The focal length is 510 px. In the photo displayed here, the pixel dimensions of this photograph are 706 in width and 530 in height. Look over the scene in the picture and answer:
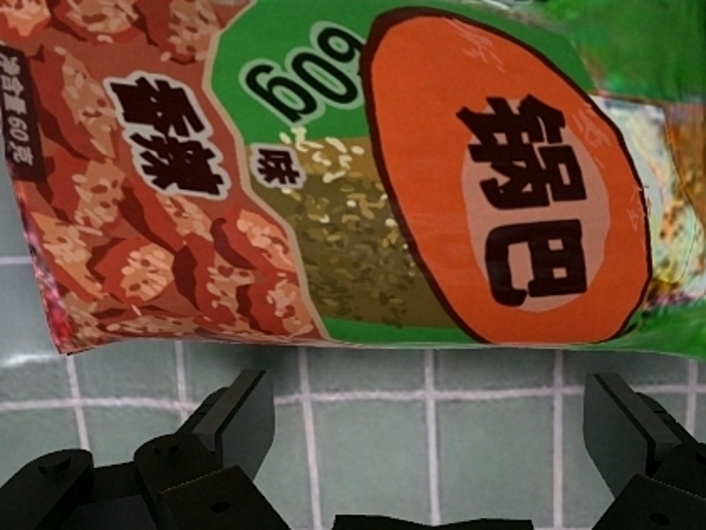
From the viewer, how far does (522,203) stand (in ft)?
0.324

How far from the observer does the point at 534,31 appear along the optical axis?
103 mm

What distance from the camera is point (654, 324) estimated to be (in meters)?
0.112

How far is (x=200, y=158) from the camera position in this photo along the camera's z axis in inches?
4.37

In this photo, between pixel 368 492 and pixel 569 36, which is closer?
pixel 569 36

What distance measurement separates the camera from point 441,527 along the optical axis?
0.264 feet

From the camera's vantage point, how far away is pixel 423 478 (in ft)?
0.537

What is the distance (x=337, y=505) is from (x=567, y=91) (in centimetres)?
14.2

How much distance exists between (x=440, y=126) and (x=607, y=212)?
38 mm

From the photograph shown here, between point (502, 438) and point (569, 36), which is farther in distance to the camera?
point (502, 438)

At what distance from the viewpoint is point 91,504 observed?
0.315 feet

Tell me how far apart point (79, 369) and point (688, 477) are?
16.9 centimetres

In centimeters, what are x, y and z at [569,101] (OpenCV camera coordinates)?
(4.3, -3.3, 9.8)

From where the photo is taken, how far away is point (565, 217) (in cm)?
10.0

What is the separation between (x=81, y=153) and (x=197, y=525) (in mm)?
90

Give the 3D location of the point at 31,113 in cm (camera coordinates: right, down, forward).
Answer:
(-7.8, -3.7, 12.9)

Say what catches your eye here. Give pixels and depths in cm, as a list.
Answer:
- snack bag [643,151]: 10.0 cm

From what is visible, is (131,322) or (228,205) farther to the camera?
(131,322)
